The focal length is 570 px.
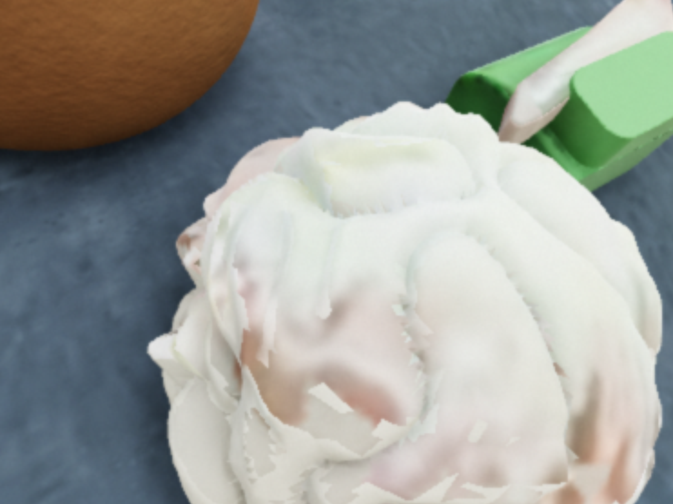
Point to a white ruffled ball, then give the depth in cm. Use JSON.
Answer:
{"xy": [387, 261], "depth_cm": 10.3}

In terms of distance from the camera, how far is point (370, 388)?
0.092m

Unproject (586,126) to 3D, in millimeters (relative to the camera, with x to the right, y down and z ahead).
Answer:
(81, -40, 174)

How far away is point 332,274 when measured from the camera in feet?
0.324

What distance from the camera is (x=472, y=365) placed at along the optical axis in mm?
95

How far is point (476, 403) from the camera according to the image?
0.093 m

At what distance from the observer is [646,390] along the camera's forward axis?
0.351ft

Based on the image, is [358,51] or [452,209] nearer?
[452,209]

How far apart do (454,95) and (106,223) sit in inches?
5.34

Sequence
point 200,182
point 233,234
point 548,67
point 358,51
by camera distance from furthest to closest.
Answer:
1. point 358,51
2. point 200,182
3. point 548,67
4. point 233,234

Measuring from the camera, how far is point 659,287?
0.713 ft

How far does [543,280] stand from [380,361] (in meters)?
0.037

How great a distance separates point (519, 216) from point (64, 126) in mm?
129

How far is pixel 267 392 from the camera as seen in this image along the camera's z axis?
95mm

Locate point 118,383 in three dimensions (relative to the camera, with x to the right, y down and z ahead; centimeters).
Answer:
(-6.4, 3.9, 17.9)

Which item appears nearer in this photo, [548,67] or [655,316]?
[655,316]

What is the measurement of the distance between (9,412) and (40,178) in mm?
75

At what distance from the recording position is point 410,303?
0.100 m
